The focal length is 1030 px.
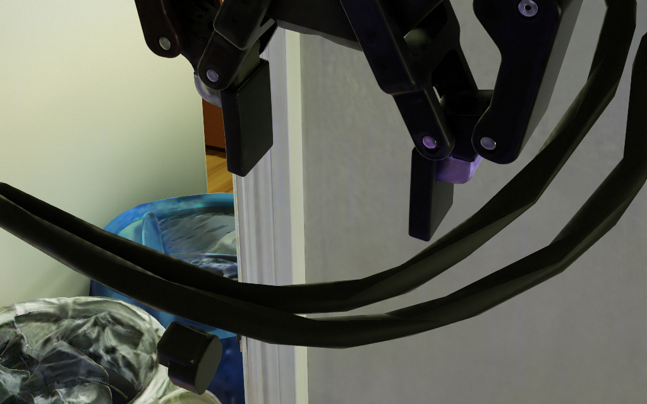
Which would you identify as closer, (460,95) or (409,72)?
(409,72)

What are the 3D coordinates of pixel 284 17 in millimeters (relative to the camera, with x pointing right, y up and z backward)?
(-12, 55, -306)

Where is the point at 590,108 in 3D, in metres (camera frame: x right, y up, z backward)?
(0.048, 0.017, -0.185)

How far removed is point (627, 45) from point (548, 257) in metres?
0.042

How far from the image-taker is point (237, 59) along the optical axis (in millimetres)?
323

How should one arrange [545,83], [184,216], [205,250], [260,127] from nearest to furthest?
[545,83] < [260,127] < [205,250] < [184,216]

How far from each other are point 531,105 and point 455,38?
41 millimetres

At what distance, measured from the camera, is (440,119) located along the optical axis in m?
0.299

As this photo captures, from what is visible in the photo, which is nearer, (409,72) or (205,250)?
(409,72)

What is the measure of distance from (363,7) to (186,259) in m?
1.778

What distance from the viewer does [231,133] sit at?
1.148 ft

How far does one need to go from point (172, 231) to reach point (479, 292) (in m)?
2.034

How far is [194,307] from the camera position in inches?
6.78

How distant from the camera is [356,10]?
281mm

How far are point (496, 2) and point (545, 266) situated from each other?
0.110m

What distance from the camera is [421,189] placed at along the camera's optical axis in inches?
12.69

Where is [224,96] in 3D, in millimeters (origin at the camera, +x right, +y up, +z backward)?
(-33, 35, -340)

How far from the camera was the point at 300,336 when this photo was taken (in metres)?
0.172

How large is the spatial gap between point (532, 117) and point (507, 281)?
122 mm

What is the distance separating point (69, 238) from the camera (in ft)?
0.588

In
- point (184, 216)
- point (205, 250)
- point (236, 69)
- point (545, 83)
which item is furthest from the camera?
point (184, 216)

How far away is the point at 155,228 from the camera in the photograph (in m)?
2.128

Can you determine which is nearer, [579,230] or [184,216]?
[579,230]
